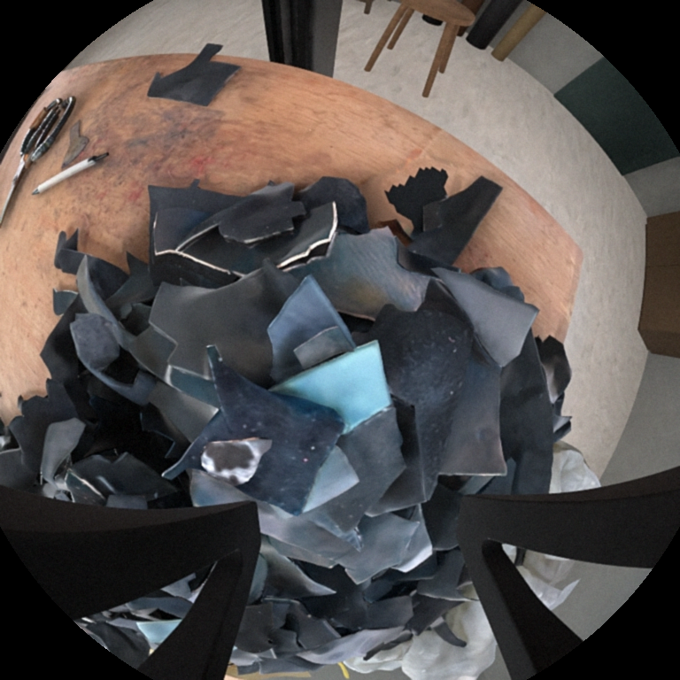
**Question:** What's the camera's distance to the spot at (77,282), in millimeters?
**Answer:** It's about 130 millimeters away.

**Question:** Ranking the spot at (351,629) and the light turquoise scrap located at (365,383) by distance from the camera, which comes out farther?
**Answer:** The spot at (351,629) is the more distant one.

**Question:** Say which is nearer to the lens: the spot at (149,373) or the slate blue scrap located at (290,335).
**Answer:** The slate blue scrap located at (290,335), by the look of it.

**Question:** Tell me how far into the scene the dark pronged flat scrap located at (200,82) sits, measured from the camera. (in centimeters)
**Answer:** 14.1 centimeters from the camera.

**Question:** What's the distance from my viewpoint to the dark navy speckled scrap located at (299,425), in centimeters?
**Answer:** The dark navy speckled scrap located at (299,425) sits about 8.7 centimeters away.

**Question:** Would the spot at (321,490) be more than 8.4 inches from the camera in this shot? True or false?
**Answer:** false

